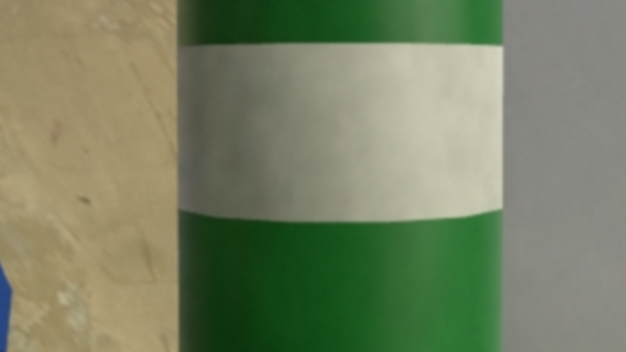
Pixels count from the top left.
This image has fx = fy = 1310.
What's the distance from my viewpoint to the surface at (93, 236) in cm?
=> 55.4 centimetres
At what distance from the camera does the surface at (149, 290) appear in cm?
=> 55.6 centimetres
Depth comparison between the surface at (172, 304) and the surface at (431, 72): which is farther?
=> the surface at (172, 304)
Distance of the surface at (582, 133) from the lens in cm?
=> 63.5 centimetres
Could you figure out which of the surface at (394, 317) and the surface at (42, 113) is farther away?
=> the surface at (42, 113)
Next, the distance between the surface at (149, 290) and the surface at (93, 236). (in cm)
=> 3.2 centimetres
